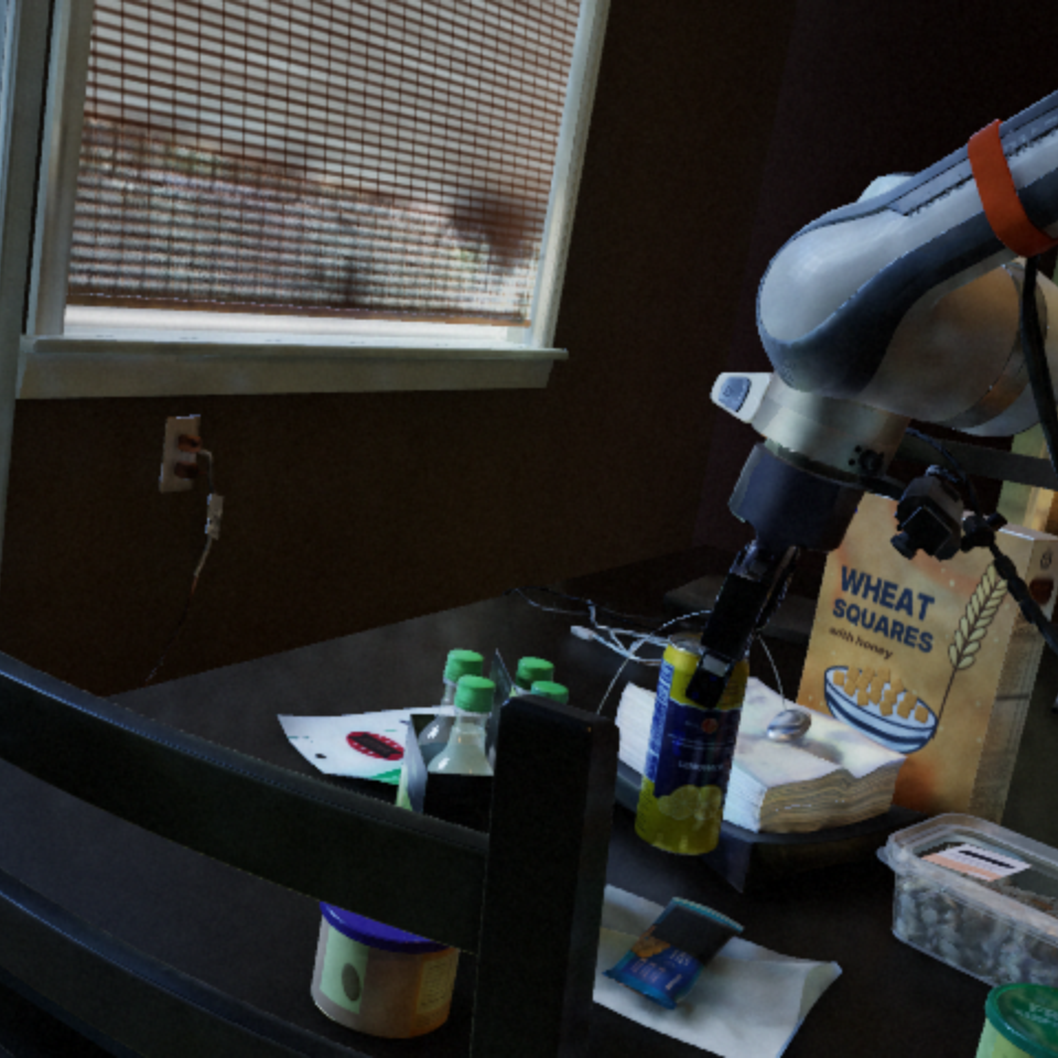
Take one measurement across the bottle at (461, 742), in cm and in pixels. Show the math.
Actual span ≈ 4.3 cm
Opposite edges: (460, 773), (463, 709)
Apparent span = sqrt((463 - 460)^2 + (773 - 709)^2) = 64 px
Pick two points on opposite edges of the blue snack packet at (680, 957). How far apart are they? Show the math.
Actual span ≈ 4.9 cm
Opposite edges: (648, 927), (700, 976)
Apparent span = sqrt((700 - 648)^2 + (976 - 927)^2) = 71 px
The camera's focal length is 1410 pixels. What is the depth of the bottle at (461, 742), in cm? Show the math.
Depth = focal length * actual span / apparent span = 1410 * 4.3 / 64 = 94.7 cm
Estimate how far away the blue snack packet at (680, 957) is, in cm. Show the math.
Depth = focal length * actual span / apparent span = 1410 * 4.9 / 71 = 97.3 cm
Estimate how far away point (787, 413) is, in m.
0.87
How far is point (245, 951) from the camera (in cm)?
87.7
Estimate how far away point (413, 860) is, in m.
0.54
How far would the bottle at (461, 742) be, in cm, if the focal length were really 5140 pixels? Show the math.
Depth = focal length * actual span / apparent span = 5140 * 4.3 / 64 = 345.3 cm
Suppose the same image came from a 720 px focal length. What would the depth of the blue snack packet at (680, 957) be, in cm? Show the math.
Depth = focal length * actual span / apparent span = 720 * 4.9 / 71 = 49.7 cm
